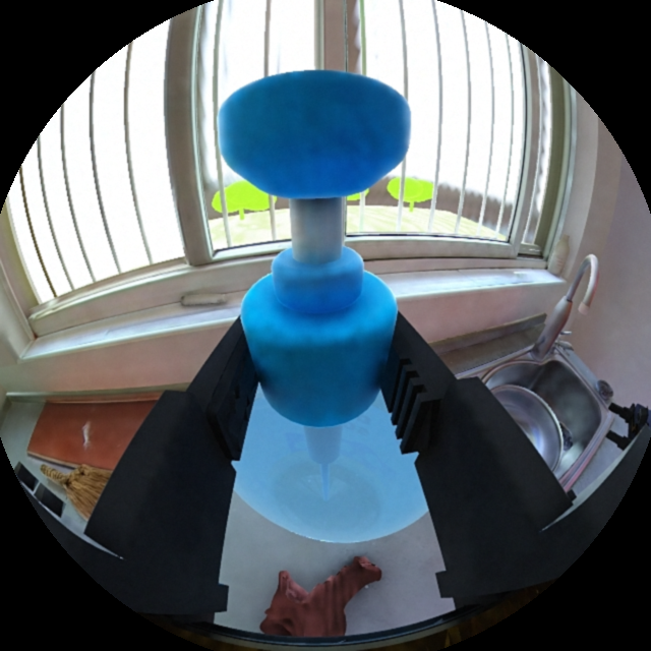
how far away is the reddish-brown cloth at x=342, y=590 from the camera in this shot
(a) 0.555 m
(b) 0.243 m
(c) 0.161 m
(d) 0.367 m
c

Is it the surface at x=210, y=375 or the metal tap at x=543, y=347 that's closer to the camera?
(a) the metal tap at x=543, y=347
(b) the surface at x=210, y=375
b

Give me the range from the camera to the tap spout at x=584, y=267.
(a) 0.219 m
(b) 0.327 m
b

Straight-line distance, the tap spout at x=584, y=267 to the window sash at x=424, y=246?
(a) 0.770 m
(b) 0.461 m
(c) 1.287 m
b

